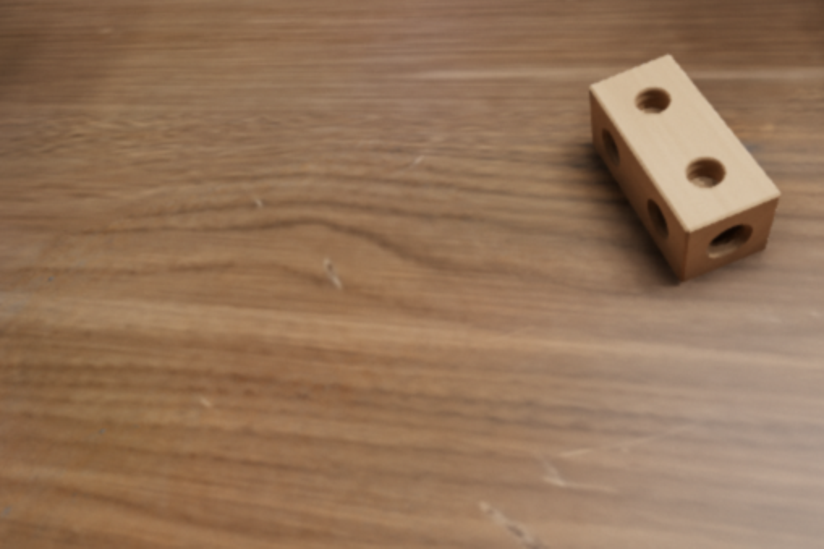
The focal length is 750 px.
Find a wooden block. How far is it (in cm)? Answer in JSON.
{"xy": [729, 224], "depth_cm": 19.4}
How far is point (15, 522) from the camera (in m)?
0.21
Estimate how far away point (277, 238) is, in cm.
25.0
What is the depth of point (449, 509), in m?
0.19
